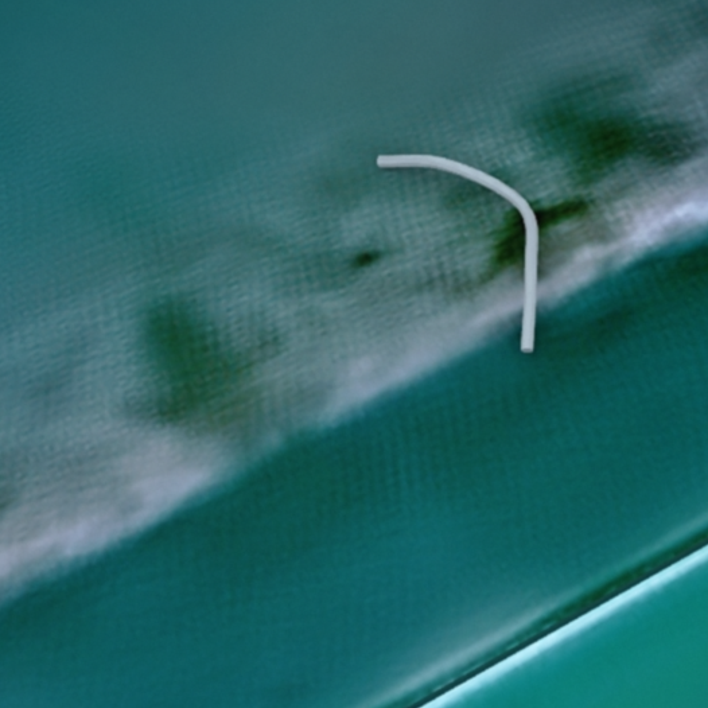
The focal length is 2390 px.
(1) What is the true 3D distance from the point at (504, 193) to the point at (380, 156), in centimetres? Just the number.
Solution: 2.4
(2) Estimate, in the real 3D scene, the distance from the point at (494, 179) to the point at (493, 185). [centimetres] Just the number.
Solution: 0.1
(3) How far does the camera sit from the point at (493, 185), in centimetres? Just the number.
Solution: 41.3
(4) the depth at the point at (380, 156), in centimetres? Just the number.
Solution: 42.1
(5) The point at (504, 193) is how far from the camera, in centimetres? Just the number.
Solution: 41.2
